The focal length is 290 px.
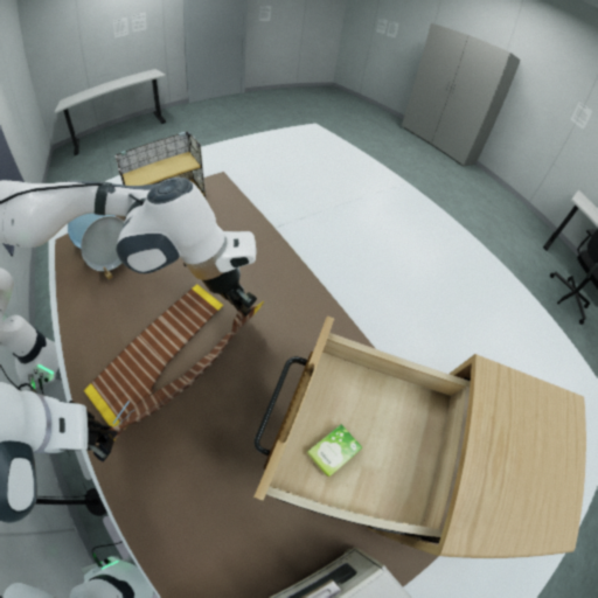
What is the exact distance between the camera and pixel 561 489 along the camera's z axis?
289 mm

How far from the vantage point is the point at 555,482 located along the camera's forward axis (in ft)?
0.98

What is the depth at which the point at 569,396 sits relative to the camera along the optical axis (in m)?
0.40

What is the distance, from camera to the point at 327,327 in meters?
0.47

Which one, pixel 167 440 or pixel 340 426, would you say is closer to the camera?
pixel 340 426

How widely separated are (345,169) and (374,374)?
3.735 feet

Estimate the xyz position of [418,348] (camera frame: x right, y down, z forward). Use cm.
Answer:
(35.6, 14.8, 81.4)

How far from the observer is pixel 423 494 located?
39.9 centimetres

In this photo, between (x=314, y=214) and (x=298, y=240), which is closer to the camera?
(x=298, y=240)

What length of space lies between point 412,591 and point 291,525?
371 mm

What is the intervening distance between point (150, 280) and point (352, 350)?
68.7cm

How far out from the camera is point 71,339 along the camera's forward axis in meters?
0.70

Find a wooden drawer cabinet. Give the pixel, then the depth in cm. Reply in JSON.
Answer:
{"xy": [486, 442], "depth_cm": 35.1}

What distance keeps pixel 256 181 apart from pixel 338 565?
4.454ft

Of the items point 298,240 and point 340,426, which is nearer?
point 340,426

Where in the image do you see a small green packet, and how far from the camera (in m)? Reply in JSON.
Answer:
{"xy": [331, 459], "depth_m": 0.415}

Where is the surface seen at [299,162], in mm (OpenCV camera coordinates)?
(3, -673, 1343)

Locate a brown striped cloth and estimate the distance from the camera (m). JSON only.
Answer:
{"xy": [122, 381], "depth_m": 0.658}

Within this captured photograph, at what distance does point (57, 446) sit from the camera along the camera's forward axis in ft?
0.85

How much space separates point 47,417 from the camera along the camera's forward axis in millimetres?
262
